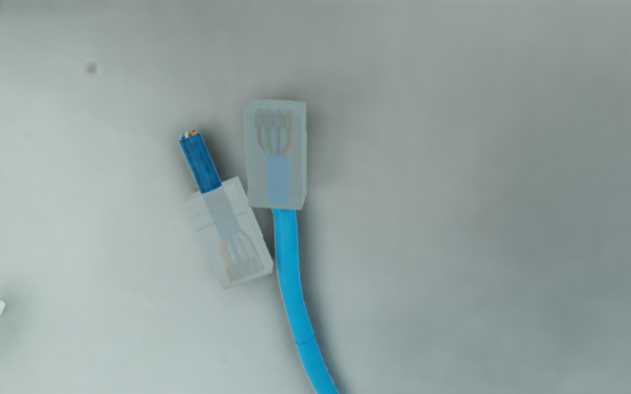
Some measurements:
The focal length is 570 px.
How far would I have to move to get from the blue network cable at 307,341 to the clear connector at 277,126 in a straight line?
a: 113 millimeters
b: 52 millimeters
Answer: b
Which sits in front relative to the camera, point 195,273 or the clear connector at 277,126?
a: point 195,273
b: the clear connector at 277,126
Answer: b
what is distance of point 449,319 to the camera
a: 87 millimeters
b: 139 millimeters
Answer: b
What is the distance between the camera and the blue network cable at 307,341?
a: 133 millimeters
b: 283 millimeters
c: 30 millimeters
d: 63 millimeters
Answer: a
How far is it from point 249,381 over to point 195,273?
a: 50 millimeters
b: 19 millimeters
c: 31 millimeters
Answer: c
